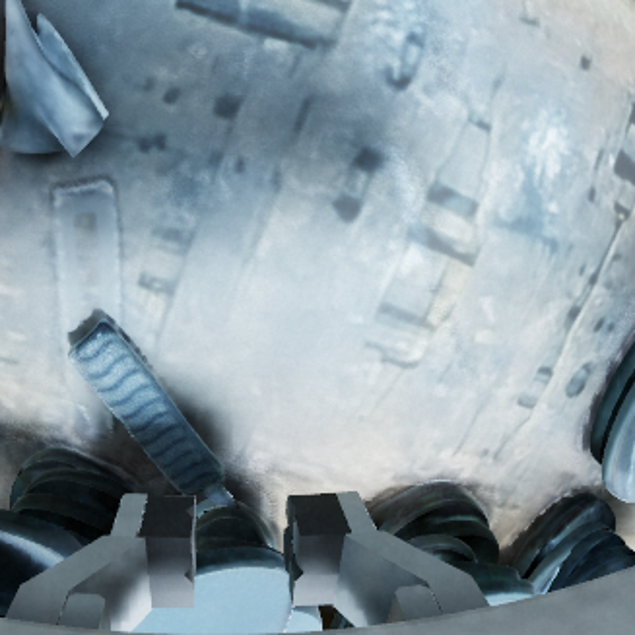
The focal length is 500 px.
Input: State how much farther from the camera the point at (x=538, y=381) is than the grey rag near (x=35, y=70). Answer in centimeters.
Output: 11 cm
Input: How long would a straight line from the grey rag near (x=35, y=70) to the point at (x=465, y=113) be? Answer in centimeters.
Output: 17 cm
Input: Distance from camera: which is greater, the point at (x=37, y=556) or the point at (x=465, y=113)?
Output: The point at (x=465, y=113)
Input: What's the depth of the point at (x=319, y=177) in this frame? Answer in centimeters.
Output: 19 cm
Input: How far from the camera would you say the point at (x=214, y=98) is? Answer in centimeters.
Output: 17 cm
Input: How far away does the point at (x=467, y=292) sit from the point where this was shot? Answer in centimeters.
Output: 23 cm
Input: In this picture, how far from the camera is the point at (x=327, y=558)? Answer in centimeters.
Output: 8 cm
